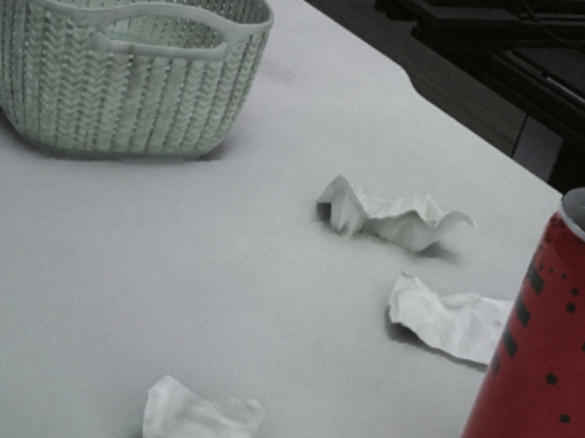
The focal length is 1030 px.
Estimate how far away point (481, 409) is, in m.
0.390
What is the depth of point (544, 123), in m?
0.977
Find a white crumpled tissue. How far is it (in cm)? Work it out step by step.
Location: (414, 231)
Edge pixels: (315, 200), (450, 229)
Span in pixels = √((450 - 315)² + (229 - 200)²) = 138 px
True span ≈ 8.0 cm
Distance = focal length · true span / span in pixels = 1030 · 8.0 / 138 = 59.7 cm
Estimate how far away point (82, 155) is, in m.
0.584
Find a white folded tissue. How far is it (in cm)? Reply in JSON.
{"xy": [458, 330], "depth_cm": 52.8}
